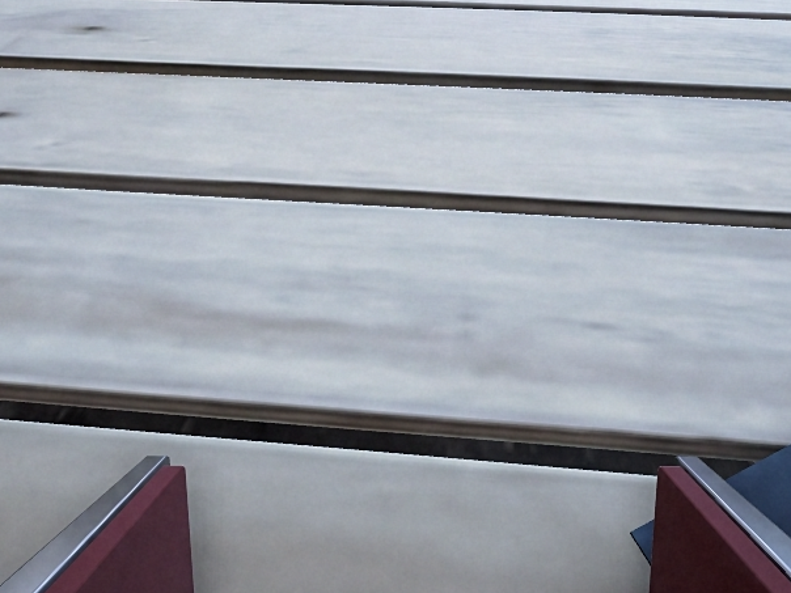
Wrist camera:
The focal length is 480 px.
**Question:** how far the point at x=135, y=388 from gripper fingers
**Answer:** 0.069 meters

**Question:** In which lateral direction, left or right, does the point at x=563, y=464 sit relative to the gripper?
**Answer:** right

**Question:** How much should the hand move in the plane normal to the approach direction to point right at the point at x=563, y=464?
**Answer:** right 0.137 meters, down 0.205 meters

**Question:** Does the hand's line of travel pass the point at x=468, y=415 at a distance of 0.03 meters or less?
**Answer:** yes

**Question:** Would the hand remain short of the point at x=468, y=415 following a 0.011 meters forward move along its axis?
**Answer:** yes

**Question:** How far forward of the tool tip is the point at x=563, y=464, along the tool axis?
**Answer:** 0.362 meters

